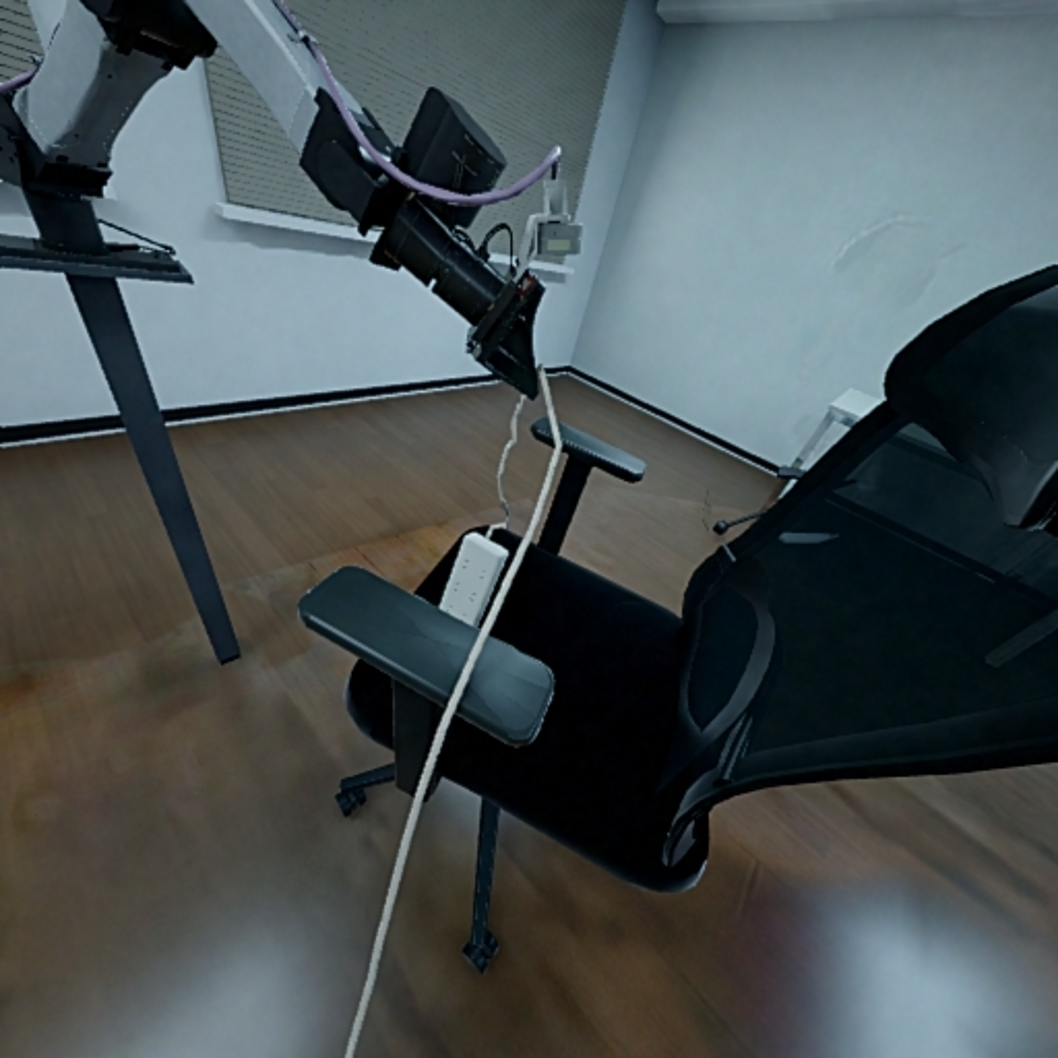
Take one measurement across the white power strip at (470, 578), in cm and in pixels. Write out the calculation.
True span ≈ 7.5 cm
Opposite edges: (452, 571), (493, 587)
Span in the image = √((493 − 452)² + (587 − 571)²) = 44 px
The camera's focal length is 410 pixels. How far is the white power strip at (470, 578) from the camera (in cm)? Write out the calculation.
Distance from the camera = focal length × true span ÷ span in the image = 410 × 7.5 ÷ 44 = 69.9 cm
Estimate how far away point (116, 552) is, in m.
1.304
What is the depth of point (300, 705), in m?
1.072
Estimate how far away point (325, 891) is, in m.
0.811
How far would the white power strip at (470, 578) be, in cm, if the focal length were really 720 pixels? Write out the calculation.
Distance from the camera = focal length × true span ÷ span in the image = 720 × 7.5 ÷ 44 = 122.7 cm
